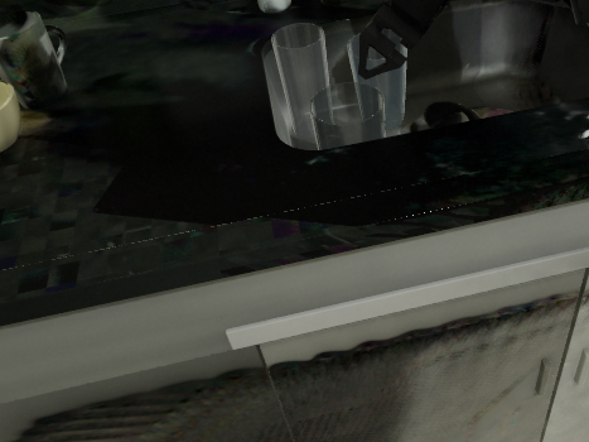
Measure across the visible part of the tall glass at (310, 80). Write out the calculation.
True span ≈ 6.7 cm
Edge pixels: (284, 87), (329, 76)
Apparent span = √((329 − 284)² + (87 − 76)²) = 46 px
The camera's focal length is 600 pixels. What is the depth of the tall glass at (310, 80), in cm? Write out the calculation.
Distance = focal length × true span / apparent span = 600 × 6.7 / 46 = 87.4 cm
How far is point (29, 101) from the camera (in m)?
0.767
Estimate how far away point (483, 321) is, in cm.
79.1
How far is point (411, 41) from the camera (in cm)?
76.3
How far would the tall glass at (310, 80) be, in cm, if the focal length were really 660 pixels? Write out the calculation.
Distance = focal length × true span / apparent span = 660 × 6.7 / 46 = 96.1 cm
